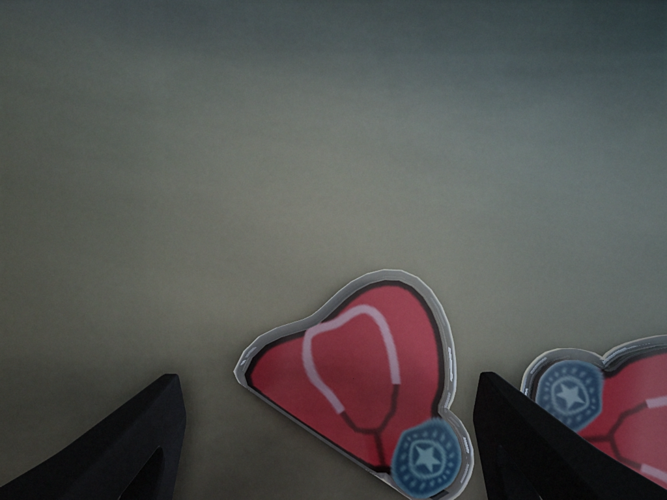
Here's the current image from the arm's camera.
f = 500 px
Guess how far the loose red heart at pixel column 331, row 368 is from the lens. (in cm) 12.0 centimeters
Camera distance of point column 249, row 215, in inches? 5.1 inches
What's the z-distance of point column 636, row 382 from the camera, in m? 0.119 meters
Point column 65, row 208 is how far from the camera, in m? 0.129 meters
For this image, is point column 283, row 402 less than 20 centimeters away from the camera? yes
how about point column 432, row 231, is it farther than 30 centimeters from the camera no
